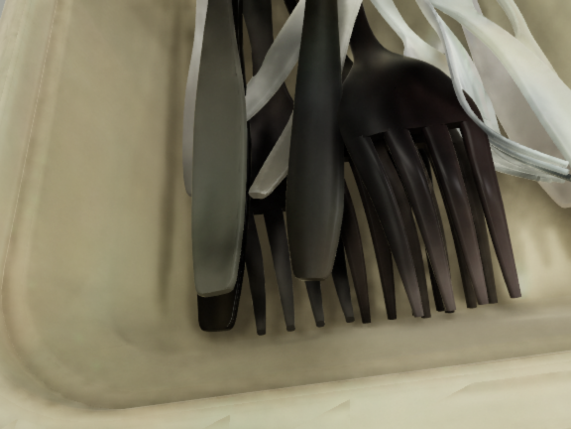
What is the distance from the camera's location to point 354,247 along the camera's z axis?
0.303ft

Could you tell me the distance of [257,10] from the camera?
134mm

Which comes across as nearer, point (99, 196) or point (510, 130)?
point (99, 196)

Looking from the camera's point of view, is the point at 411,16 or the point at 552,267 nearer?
the point at 552,267

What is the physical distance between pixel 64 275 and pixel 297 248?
0.132ft

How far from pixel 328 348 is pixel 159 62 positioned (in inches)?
3.66

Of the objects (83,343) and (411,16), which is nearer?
(83,343)

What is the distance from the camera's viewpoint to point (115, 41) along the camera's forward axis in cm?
10.4

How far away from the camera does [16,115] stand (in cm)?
7.0

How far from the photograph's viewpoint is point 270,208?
111 mm

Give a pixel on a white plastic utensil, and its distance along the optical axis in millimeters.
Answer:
[465,72], 103 millimeters

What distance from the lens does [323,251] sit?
0.083 meters

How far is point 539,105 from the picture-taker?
90 millimetres

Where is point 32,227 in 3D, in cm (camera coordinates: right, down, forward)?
(-3.9, 0.2, 6.6)

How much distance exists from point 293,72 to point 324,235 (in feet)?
0.233

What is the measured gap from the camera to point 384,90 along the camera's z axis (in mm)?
94

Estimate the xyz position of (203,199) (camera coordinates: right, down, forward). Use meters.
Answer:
(-0.017, -0.003, 0.091)
